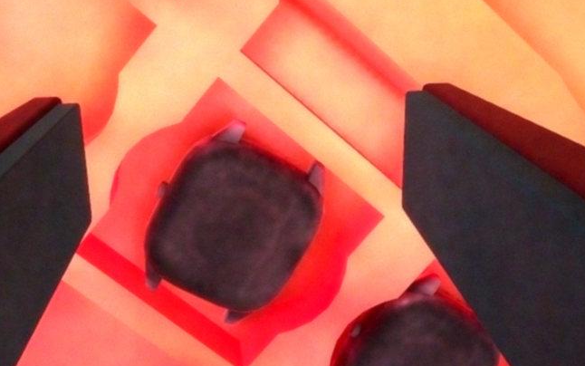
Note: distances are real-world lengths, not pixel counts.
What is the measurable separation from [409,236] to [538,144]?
11.5cm

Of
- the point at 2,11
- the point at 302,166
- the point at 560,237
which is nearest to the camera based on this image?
the point at 560,237

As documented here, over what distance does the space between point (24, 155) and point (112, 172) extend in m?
0.096

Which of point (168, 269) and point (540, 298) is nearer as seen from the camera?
point (540, 298)

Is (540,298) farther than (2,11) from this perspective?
No

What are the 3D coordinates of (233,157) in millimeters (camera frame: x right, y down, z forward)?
(-16, -7, 176)

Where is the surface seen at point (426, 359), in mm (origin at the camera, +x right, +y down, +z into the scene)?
(39, 51, 200)

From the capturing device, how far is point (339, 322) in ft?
0.620

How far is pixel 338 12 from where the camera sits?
124 mm

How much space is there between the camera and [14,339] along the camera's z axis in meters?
0.068

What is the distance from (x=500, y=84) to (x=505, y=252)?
0.234 ft

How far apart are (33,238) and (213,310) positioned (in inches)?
5.18

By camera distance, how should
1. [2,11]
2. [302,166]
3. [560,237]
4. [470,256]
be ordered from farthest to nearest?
1. [302,166]
2. [2,11]
3. [470,256]
4. [560,237]

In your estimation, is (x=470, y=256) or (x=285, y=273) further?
(x=285, y=273)

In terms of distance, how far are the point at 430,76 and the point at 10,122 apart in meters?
0.078

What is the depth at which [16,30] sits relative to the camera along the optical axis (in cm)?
17.1

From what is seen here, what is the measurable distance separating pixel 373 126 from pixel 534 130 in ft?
0.382

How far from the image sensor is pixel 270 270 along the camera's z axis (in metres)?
0.187

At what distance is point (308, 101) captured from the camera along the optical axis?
188mm

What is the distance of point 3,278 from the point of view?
65mm

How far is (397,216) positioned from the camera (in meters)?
0.182

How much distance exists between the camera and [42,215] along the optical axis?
79 millimetres

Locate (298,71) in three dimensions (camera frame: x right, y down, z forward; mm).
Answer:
(2, -31, 185)
